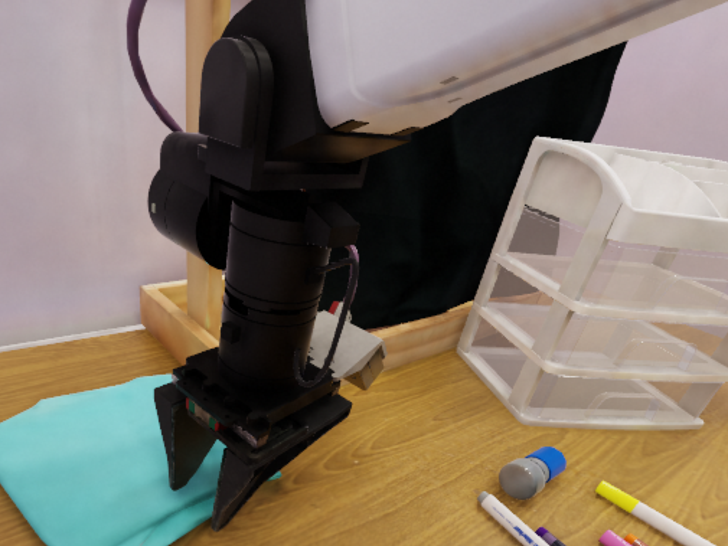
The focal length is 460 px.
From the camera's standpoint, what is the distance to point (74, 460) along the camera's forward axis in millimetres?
301

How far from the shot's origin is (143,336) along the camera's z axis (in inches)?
20.63

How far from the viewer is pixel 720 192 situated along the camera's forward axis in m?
0.550

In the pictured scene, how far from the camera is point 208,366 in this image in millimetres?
274

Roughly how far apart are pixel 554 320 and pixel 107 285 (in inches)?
20.04

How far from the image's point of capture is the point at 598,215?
486 mm

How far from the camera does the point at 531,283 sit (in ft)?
1.806

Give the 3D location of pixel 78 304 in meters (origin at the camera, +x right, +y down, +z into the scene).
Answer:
(-0.360, 0.044, 0.516)

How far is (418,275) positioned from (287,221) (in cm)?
39.4

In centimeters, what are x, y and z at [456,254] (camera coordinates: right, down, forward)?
(9.7, -0.5, 62.7)

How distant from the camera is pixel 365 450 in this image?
1.359 ft

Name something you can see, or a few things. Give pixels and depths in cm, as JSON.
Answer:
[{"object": "white drawer organizer", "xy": [699, 271], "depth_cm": 50.4}]

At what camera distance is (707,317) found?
0.522 metres
